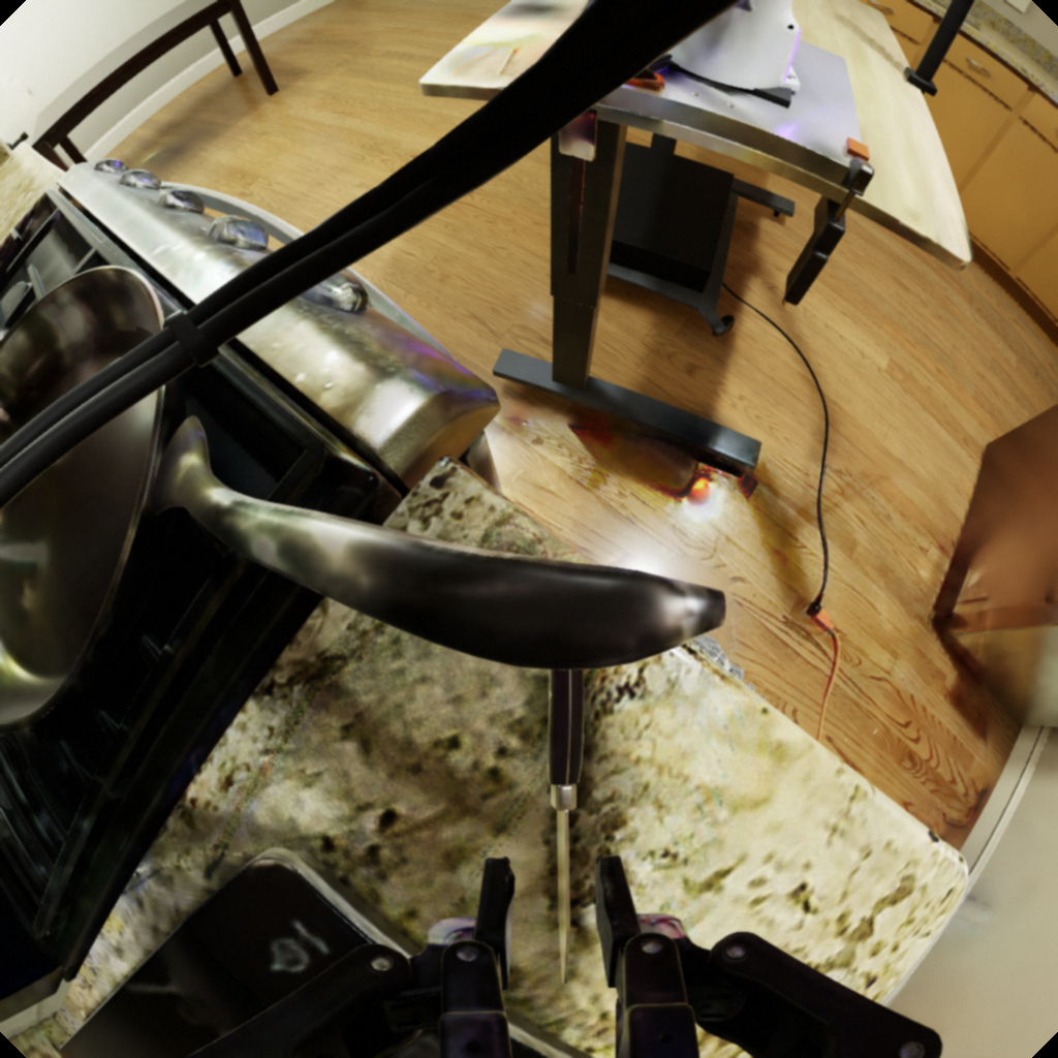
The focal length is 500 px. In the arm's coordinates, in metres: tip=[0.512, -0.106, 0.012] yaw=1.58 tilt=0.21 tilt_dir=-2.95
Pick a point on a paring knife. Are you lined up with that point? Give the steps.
Paring knife: at (572, 717)
Going straight down, the gripper lands at: (551, 805)
Error right in the picture ~ 0.008 m
Error up in the picture ~ 0.044 m
Picture right, in the arm's axes = (cos(yaw), sin(yaw)) = (cos(1.58), sin(1.58)) = (-0.009, 1.000)
Picture up, in the arm's axes = (-sin(yaw), cos(yaw)) = (-1.000, -0.009)
Move = error right * picture right + error up * picture up = 0.008 * (-0.009, 1.000) + 0.044 * (-1.000, -0.009) = (-0.044, 0.008) m
Target = tip + move = (0.512, -0.106) + (-0.044, 0.008) = (0.468, -0.098) m
Length of the move = sqrt((-0.044)**2 + 0.008**2) = 0.045 m
Lined up (within 0.02 m)? 0.045 >= 0.02, so no
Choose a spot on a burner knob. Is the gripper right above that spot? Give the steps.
Burner knob: at (223, 226)
Going straight down, the gripper lands at: (551, 805)
Error right in the picture ~ -0.227 m
Error up in the picture ~ 0.345 m
Picture right, in the arm's axes = (cos(yaw), sin(yaw)) = (cos(1.58), sin(1.58)) = (-0.009, 1.000)
Picture up, in the arm's axes = (-sin(yaw), cos(yaw)) = (-1.000, -0.009)
Move = error right * picture right + error up * picture up = -0.227 * (-0.009, 1.000) + 0.345 * (-1.000, -0.009) = (-0.343, -0.230) m
Target = tip + move = (0.512, -0.106) + (-0.343, -0.230) = (0.169, -0.336) m
Length of the move = sqrt((-0.343)**2 + (-0.230)**2) = 0.413 m
Lined up (within 0.02 m)? 0.413 >= 0.02, so no
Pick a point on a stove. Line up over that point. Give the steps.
Stove: at (214, 597)
Going straight down, the gripper lands at: (551, 805)
Error right in the picture ~ -0.154 m
Error up in the picture ~ 0.088 m
Picture right, in the arm's axes = (cos(yaw), sin(yaw)) = (cos(1.58), sin(1.58)) = (-0.009, 1.000)
Picture up, in the arm's axes = (-sin(yaw), cos(yaw)) = (-1.000, -0.009)
Move = error right * picture right + error up * picture up = -0.154 * (-0.009, 1.000) + 0.088 * (-1.000, -0.009) = (-0.087, -0.155) m
Target = tip + move = (0.512, -0.106) + (-0.087, -0.155) = (0.425, -0.261) m
Length of the move = sqrt((-0.087)**2 + (-0.155)**2) = 0.178 m
Lined up already (within 0.02 m)? 0.178 >= 0.02, so no
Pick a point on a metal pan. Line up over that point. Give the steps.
Metal pan: at (54, 534)
Going straight down, the gripper lands at: (551, 805)
Error right in the picture ~ -0.294 m
Error up in the picture ~ 0.119 m
Picture right, in the arm's axes = (cos(yaw), sin(yaw)) = (cos(1.58), sin(1.58)) = (-0.009, 1.000)
Picture up, in the arm's axes = (-sin(yaw), cos(yaw)) = (-1.000, -0.009)
Move = error right * picture right + error up * picture up = -0.294 * (-0.009, 1.000) + 0.119 * (-1.000, -0.009) = (-0.116, -0.295) m
Target = tip + move = (0.512, -0.106) + (-0.116, -0.295) = (0.396, -0.401) m
Length of the move = sqrt((-0.116)**2 + (-0.295)**2) = 0.317 m
Lined up already (within 0.02 m)? 0.317 >= 0.02, so no
